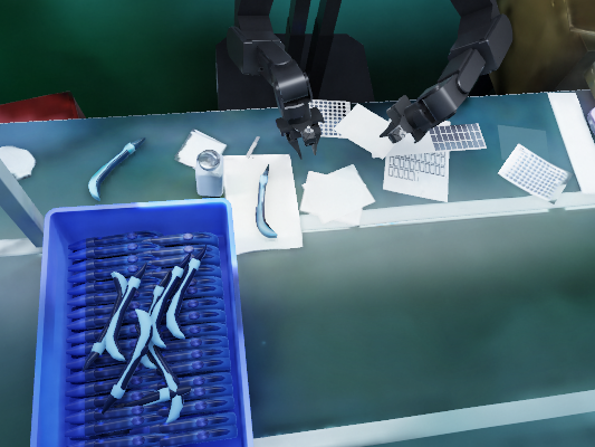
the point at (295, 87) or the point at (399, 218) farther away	point at (399, 218)
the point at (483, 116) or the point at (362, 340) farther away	point at (483, 116)
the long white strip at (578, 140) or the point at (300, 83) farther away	long white strip at (578, 140)
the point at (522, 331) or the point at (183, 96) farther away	point at (183, 96)
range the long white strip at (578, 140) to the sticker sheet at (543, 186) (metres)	0.2
